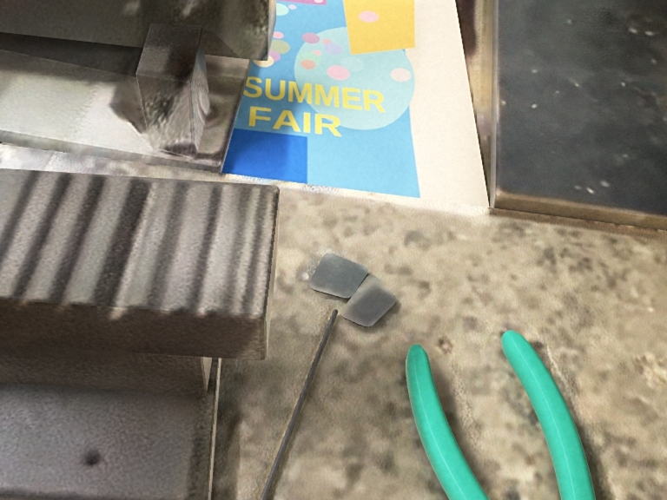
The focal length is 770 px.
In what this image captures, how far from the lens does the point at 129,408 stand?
29.4 centimetres

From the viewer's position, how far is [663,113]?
45.0 centimetres

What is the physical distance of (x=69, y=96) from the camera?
447 mm

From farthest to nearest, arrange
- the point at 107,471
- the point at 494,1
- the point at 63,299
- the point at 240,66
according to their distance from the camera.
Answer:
the point at 494,1 > the point at 240,66 > the point at 107,471 > the point at 63,299

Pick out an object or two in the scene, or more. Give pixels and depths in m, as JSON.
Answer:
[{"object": "green handled pliers", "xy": [570, 487], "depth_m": 0.286}, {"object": "small metal offcut", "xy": [334, 279], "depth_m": 0.355}, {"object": "thin dark rod", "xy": [274, 471], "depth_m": 0.290}]

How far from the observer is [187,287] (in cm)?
25.8

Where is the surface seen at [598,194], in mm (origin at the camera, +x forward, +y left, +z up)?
(398, -136, 28)

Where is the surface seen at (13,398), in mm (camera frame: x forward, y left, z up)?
(293, 121, -56)

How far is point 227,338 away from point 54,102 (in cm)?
24.7

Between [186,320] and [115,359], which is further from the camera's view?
[115,359]

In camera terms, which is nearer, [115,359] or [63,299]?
[63,299]

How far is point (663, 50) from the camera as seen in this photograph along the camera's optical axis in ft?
1.624

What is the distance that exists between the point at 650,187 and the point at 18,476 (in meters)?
0.327

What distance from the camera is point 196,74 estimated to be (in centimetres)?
40.4

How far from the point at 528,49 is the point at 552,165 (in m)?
0.108

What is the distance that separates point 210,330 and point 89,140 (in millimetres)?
208

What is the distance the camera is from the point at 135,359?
283 mm

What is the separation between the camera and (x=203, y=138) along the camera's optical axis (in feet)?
1.414
